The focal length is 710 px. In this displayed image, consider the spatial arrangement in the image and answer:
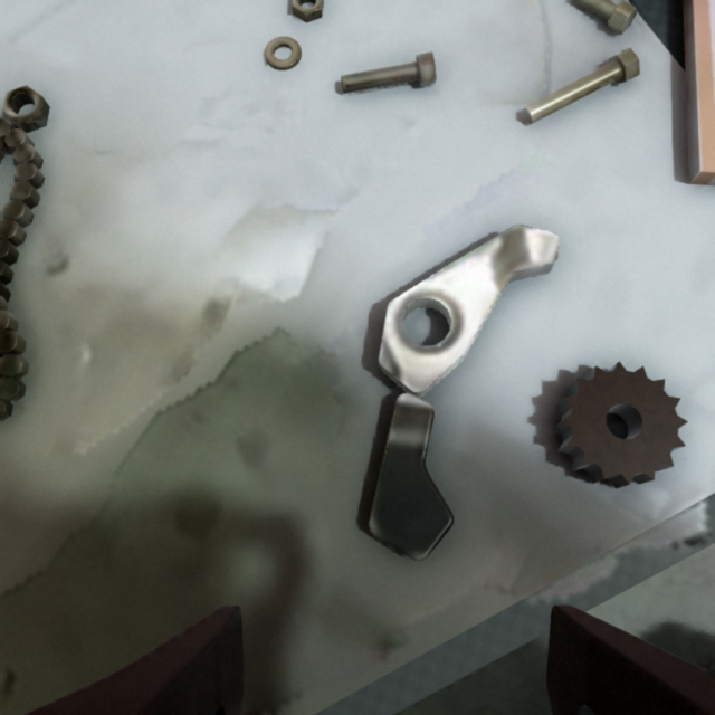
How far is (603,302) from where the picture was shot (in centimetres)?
20.4

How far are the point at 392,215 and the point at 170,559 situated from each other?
0.117m

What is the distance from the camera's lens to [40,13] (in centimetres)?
24.2

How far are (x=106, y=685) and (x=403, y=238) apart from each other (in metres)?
0.163

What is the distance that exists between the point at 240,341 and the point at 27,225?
3.08 inches

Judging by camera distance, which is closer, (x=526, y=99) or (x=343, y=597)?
(x=343, y=597)

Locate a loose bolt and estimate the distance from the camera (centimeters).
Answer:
(622, 11), 22.0 centimeters

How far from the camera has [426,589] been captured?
0.186 m

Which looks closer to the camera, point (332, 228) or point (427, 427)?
point (427, 427)

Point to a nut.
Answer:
[307, 13]

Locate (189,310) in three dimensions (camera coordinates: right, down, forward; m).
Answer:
(-0.050, -0.014, 0.210)

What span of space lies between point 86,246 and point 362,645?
14.1 cm

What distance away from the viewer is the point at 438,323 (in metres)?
0.205

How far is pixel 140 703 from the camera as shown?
65 millimetres

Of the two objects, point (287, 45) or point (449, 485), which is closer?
point (449, 485)

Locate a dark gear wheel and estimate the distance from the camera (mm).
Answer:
[648,438], 181 mm

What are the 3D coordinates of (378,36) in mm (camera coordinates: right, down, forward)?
(7, -105, 232)

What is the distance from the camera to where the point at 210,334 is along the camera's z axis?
20.8 cm

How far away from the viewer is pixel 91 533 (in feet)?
0.638

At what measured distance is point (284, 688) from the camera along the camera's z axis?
181 millimetres
